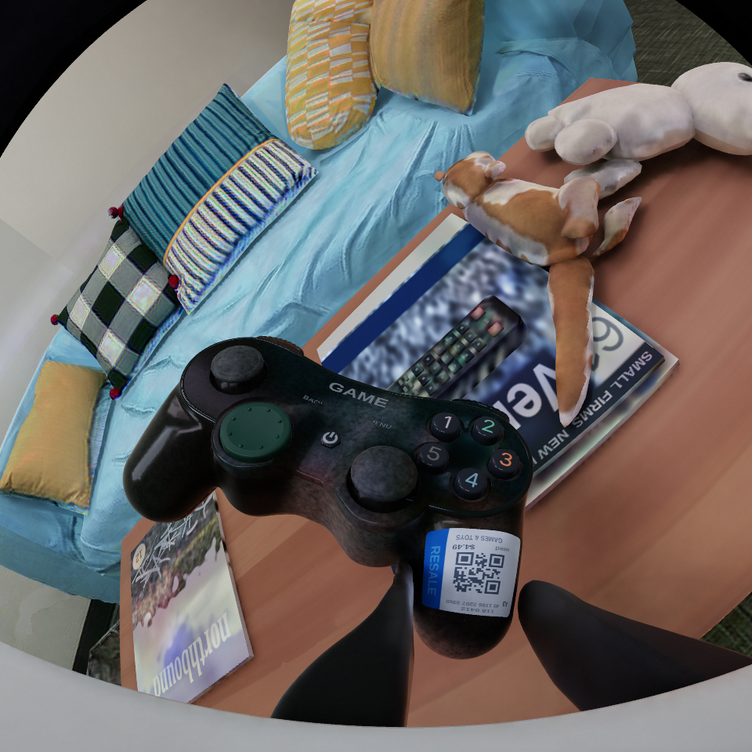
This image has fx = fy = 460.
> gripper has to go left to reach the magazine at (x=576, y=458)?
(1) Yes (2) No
2
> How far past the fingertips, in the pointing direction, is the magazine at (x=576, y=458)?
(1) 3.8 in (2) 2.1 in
1
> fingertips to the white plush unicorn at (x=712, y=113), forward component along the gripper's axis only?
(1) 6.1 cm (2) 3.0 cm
1
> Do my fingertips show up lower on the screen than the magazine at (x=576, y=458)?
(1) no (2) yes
2
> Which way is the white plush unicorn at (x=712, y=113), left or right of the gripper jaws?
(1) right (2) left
1
